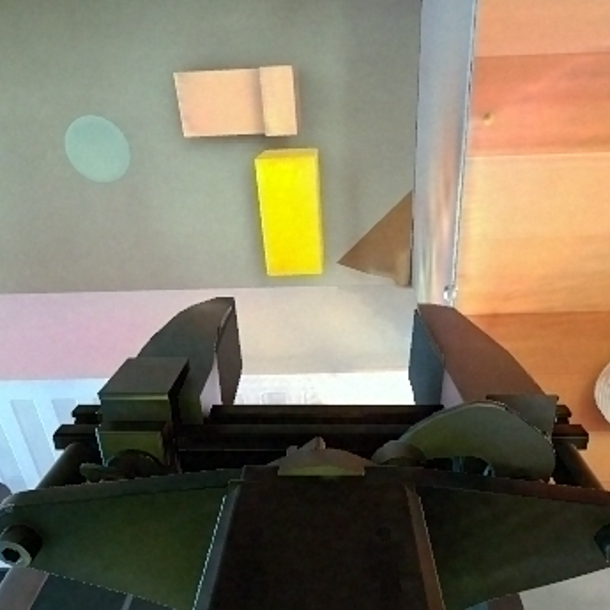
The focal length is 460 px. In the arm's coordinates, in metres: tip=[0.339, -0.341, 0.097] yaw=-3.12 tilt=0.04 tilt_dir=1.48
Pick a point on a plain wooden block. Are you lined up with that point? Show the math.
Plain wooden block: at (225, 103)
Spot straight below the gripper: (330, 213)
Error right in the image ≈ -0.051 m
Error up in the image ≈ 0.057 m
Image right, in the arm's axes = (cos(yaw), sin(yaw)) = (cos(-3.12), sin(-3.12)) = (-1.000, -0.022)
Image up, in the arm's axes = (-sin(yaw), cos(yaw)) = (0.022, -1.000)
Move = error right · image right + error up · image up = -0.051 · (-1.000, -0.022) + 0.057 · (0.022, -1.000) = (0.052, -0.056) m
Target = tip + move = (0.339, -0.341) + (0.052, -0.056) = (0.391, -0.397) m
Length of the move = √(0.052² + (-0.056)²) = 0.076 m
Lined up (within 0.02 m)? 0.076 ≥ 0.02, so no
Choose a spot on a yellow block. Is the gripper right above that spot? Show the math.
Yellow block: at (301, 204)
Spot straight below the gripper: (330, 213)
Error right in the image ≈ -0.015 m
Error up in the image ≈ 0.012 m
Image right, in the arm's axes = (cos(yaw), sin(yaw)) = (cos(-3.12), sin(-3.12)) = (-1.000, -0.022)
Image up, in the arm's axes = (-sin(yaw), cos(yaw)) = (0.022, -1.000)
Move = error right · image right + error up · image up = -0.015 · (-1.000, -0.022) + 0.012 · (0.022, -1.000) = (0.015, -0.012) m
Target = tip + move = (0.339, -0.341) + (0.015, -0.012) = (0.354, -0.353) m
Length of the move = √(0.015² + (-0.012)²) = 0.019 m
Lined up (within 0.02 m)? 0.019 < 0.02, so yes
